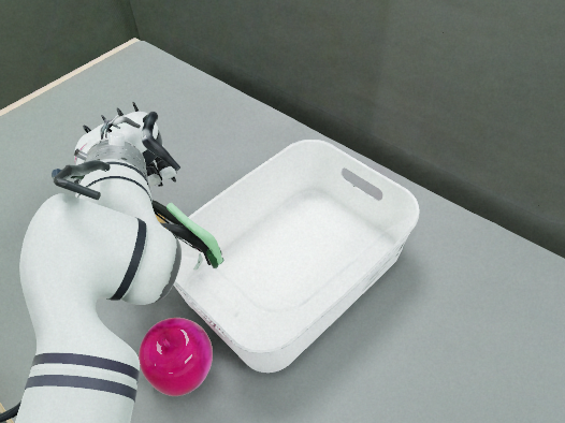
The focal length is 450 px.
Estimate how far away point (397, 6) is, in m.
0.722
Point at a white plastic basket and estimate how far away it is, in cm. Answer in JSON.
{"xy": [297, 213], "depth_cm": 64.9}
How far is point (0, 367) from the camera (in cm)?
54.0
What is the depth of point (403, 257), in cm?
59.5
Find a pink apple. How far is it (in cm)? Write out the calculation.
Position in the image: (187, 362)
Edge pixels: (149, 382), (202, 328)
Apparent span = √((202 - 149)² + (382 - 328)²) = 76 px
Real span ≈ 7.7 cm
Depth = focal length × real span / apparent span = 450 × 7.7 / 76 = 45.6 cm
